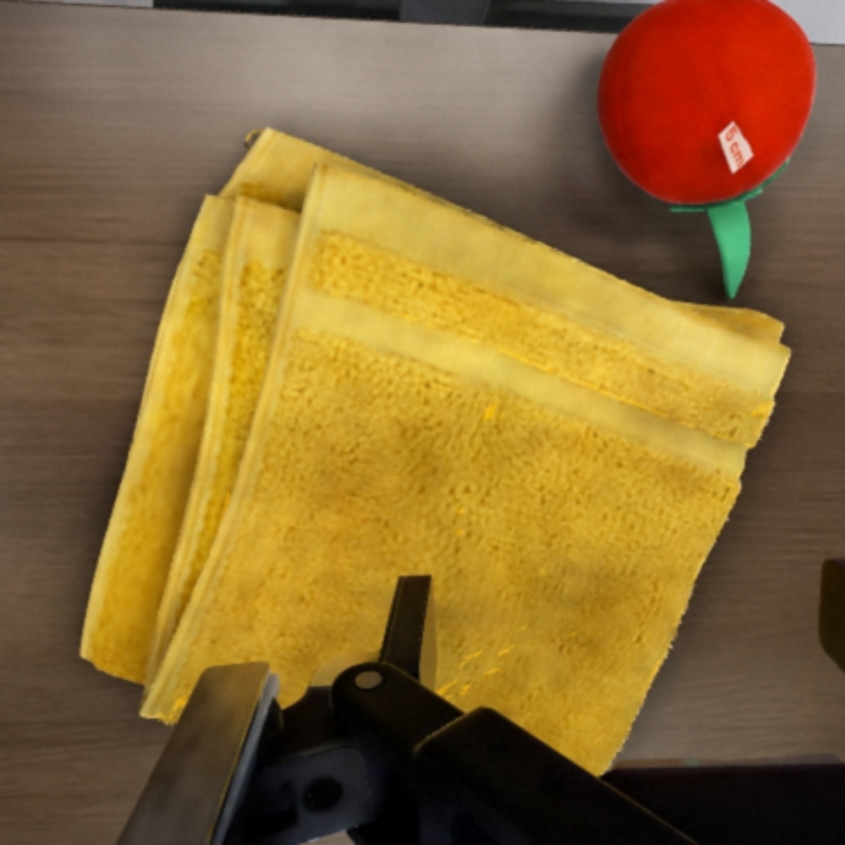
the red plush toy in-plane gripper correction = 1.7 centimetres right, then 11.6 centimetres up
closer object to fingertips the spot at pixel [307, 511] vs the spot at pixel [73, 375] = the spot at pixel [307, 511]
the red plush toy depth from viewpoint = 15.8 centimetres
